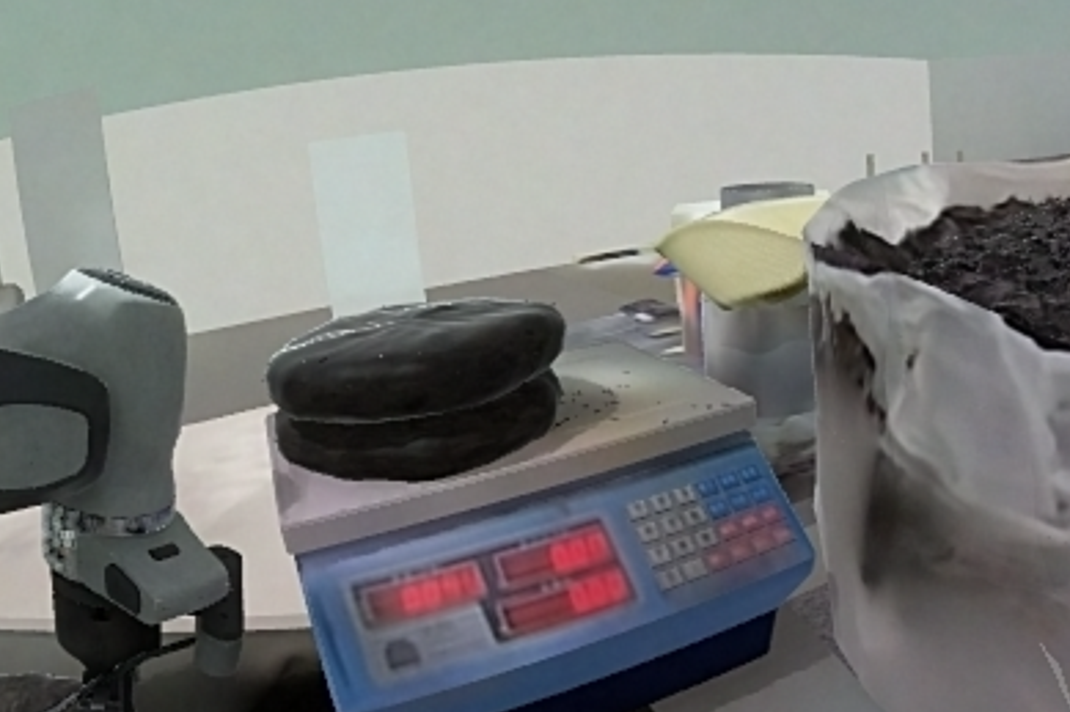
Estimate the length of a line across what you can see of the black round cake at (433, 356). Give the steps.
True span ~ 20.1 cm
Edge pixels: (264, 379), (563, 339)
Span in pixels = sqrt((563 - 264)**2 + (379 - 339)**2) = 302 px
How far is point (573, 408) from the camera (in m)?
0.579
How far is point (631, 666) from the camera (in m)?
0.480
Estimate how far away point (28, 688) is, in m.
0.462
